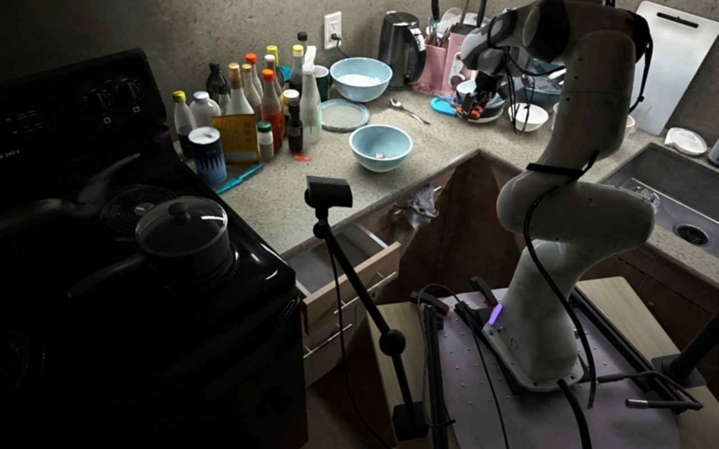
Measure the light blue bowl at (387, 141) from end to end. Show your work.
Actual size ≈ 17.3 cm
Opposite edges: (351, 148), (411, 148)
Size in pixels = 411 - 351 = 60 px
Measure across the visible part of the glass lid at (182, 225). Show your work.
Actual size ≈ 18.9 cm
Opposite edges: (134, 236), (226, 217)
Size in pixels = sqrt((226 - 134)^2 + (236 - 217)^2) = 94 px
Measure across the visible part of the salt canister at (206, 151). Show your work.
Actual size ≈ 16.0 cm
Opposite edges: (202, 127), (212, 185)
Size in pixels = sqrt((212 - 202)^2 + (185 - 127)^2) = 59 px
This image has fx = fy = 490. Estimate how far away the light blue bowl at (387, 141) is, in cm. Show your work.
Distance from the camera = focal length * actual size / size in pixels = 490 * 17.3 / 60 = 141.3 cm
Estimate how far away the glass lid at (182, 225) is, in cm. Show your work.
Distance from the camera = focal length * actual size / size in pixels = 490 * 18.9 / 94 = 98.5 cm
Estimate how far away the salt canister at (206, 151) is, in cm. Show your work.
Distance from the camera = focal length * actual size / size in pixels = 490 * 16.0 / 59 = 132.9 cm
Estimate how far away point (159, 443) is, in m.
1.081
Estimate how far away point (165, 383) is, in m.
0.984
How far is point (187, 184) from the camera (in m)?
1.312
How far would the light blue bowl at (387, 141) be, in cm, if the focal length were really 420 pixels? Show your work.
Distance from the camera = focal length * actual size / size in pixels = 420 * 17.3 / 60 = 121.1 cm
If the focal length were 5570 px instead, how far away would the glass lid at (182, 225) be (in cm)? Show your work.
Distance from the camera = focal length * actual size / size in pixels = 5570 * 18.9 / 94 = 1119.9 cm
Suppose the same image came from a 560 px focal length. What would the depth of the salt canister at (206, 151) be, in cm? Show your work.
Distance from the camera = focal length * actual size / size in pixels = 560 * 16.0 / 59 = 151.9 cm
